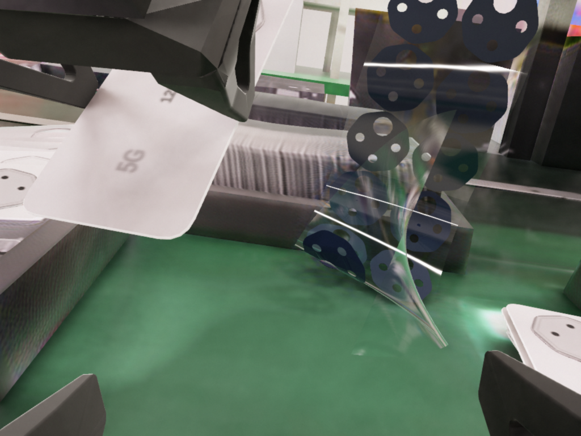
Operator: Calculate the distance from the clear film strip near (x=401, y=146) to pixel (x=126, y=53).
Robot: 16.1 cm
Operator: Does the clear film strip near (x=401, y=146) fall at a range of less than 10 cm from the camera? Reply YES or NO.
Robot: NO
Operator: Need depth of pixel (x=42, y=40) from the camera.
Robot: 13.0 cm
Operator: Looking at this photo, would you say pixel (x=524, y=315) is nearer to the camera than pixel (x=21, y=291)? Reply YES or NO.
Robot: NO
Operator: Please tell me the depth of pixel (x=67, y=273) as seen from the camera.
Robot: 28.9 cm
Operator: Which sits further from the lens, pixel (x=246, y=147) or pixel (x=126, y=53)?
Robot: pixel (x=246, y=147)
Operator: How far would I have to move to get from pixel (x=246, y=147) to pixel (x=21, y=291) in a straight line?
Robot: 23.9 cm
